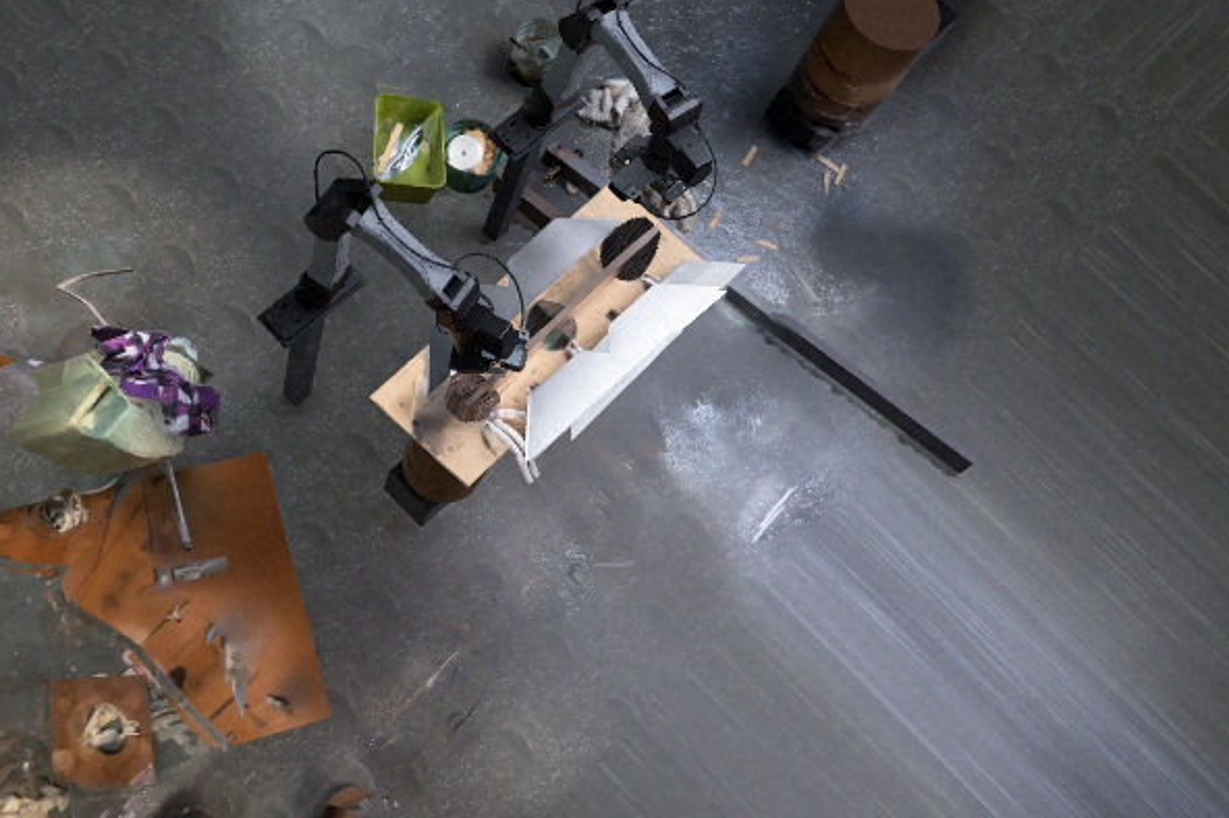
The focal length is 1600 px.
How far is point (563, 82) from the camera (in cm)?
304.4
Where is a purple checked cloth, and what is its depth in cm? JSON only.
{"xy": [146, 358], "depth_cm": 322.1}
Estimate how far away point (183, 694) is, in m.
3.192
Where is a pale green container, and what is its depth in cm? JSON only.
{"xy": [98, 420], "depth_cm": 309.1}
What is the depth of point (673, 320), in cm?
309.4
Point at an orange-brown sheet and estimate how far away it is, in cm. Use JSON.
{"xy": [212, 632], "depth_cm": 325.2}
